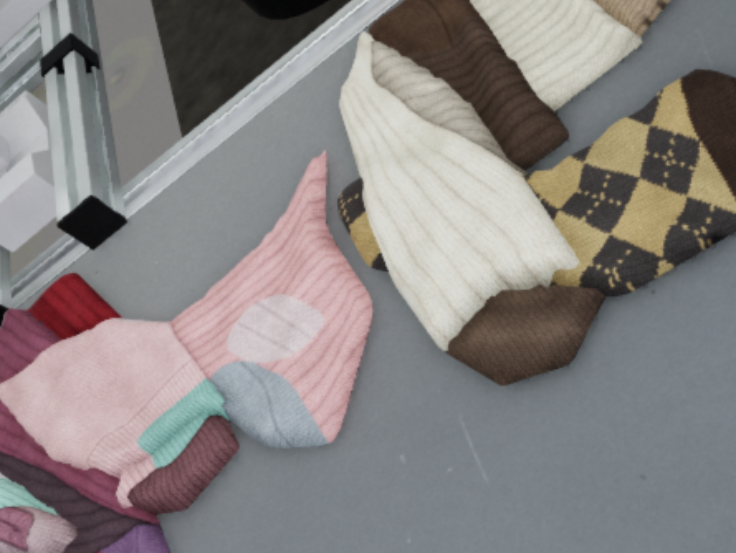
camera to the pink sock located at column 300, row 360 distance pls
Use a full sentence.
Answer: The scene depth at the pink sock located at column 300, row 360 is 50.1 centimetres.
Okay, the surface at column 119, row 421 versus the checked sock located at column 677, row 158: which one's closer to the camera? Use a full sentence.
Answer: Comparing the surface at column 119, row 421 with the checked sock located at column 677, row 158, the nearer to the camera is the checked sock located at column 677, row 158.
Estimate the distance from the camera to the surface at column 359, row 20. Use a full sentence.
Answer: In this image, the depth of the surface at column 359, row 20 is roughly 61.0 centimetres.
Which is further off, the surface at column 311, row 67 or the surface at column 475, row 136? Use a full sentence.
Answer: Between the surface at column 311, row 67 and the surface at column 475, row 136, the one lying at greater depth is the surface at column 311, row 67.
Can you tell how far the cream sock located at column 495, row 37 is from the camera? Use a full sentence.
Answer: In this image, the depth of the cream sock located at column 495, row 37 is roughly 52.9 centimetres.
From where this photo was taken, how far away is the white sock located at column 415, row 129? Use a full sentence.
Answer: The white sock located at column 415, row 129 has a depth from the camera of 53.1 centimetres.
